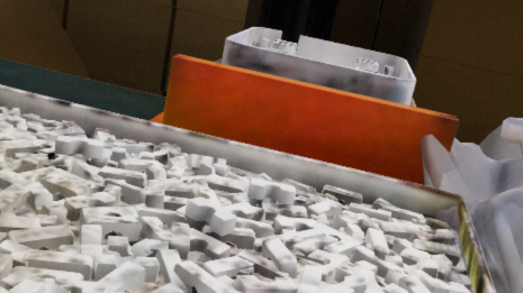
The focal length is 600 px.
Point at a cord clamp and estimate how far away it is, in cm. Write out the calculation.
Position in the image: (283, 193)
Opposite edges: (248, 187), (295, 196)
Apparent size = √((295 - 248)² + (196 - 187)²) = 48 px
Real size ≈ 1.7 cm
Depth = focal length × real size / apparent size = 600 × 1.7 / 48 = 21.2 cm
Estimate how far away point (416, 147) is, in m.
0.283
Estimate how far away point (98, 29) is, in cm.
193.2
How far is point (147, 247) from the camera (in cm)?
17.3
